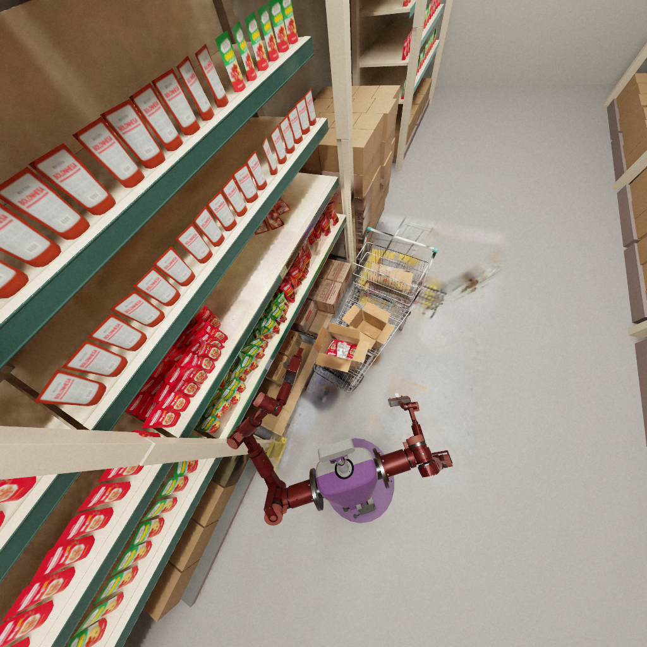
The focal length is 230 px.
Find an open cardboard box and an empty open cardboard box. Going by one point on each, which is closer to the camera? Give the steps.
Open cardboard box: pixel (359, 353), depth ≈ 176.2 cm
Empty open cardboard box: pixel (373, 332), depth ≈ 228.7 cm
Comparison: 176.2 < 228.7
Answer: open cardboard box
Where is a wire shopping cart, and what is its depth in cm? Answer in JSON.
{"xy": [356, 291], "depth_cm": 250.1}
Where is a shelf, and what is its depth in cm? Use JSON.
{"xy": [321, 251], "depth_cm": 219.2}
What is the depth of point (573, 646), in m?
1.493
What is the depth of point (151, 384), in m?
1.239
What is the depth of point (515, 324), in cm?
248.9
